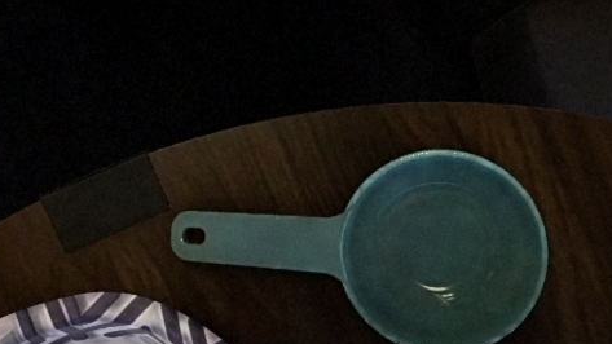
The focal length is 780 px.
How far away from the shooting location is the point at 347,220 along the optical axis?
320 millimetres

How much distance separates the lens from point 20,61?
1.389 m

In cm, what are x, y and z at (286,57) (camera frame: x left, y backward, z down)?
(3.5, -142.4, -20.8)

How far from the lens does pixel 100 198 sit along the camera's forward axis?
0.340 metres

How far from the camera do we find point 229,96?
1417 mm

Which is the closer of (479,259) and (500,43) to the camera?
(479,259)

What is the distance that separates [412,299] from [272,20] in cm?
113.1

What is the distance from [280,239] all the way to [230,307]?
0.045m

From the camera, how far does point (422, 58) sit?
1.443m

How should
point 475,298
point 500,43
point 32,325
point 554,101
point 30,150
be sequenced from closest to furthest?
point 32,325 < point 475,298 < point 554,101 < point 500,43 < point 30,150

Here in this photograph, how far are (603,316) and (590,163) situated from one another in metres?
0.071

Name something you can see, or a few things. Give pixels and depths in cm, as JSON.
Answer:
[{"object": "teal measuring cup", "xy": [399, 254], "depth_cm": 34.9}]

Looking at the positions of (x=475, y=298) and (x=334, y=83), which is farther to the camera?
(x=334, y=83)

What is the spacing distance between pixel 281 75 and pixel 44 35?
42.7cm

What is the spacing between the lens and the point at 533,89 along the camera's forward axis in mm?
1143

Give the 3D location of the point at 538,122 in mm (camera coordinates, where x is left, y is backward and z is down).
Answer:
(-105, -356, -23)

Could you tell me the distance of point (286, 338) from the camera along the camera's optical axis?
0.350 meters

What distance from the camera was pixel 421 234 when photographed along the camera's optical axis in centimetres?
34.8
